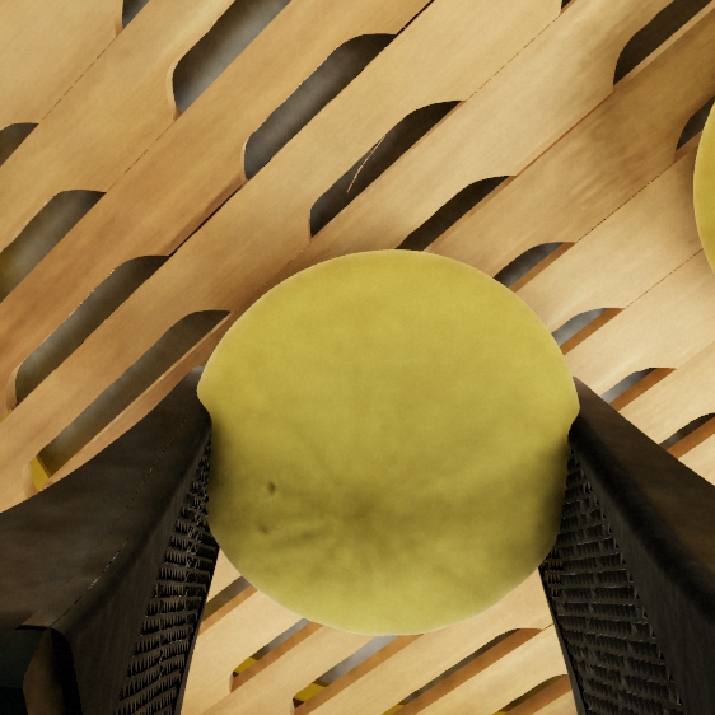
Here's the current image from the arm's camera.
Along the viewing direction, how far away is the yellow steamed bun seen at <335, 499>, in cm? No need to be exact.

9 centimeters

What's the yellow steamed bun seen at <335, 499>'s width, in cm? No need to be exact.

4 centimeters

